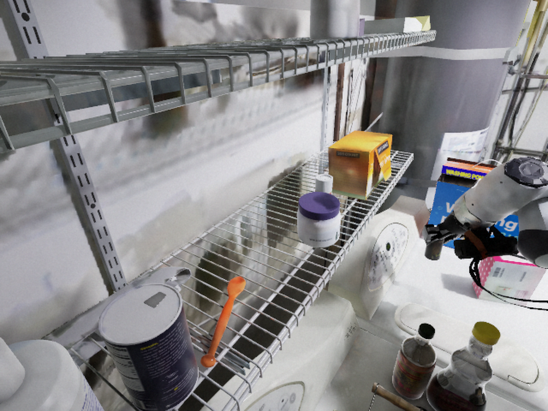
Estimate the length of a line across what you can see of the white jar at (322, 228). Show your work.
Physical size: about 8.9 cm
Opposite edges: (297, 227), (339, 230)
Apparent size = sqrt((339 - 297)^2 + (230 - 227)^2) = 42 px
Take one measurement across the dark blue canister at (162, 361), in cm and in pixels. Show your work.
Physical size: about 15.5 cm
Opposite edges: (128, 289), (182, 402)
Apparent size = sqrt((182 - 128)^2 + (402 - 289)^2) = 125 px
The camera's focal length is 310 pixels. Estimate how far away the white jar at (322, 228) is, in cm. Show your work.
Distance = focal length * physical size / apparent size = 310 * 8.9 / 42 = 65.7 cm
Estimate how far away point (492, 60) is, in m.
1.140
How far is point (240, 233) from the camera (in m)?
0.877
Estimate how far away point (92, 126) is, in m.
0.163
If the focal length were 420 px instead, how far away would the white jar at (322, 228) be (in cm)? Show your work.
Distance = focal length * physical size / apparent size = 420 * 8.9 / 42 = 89.0 cm
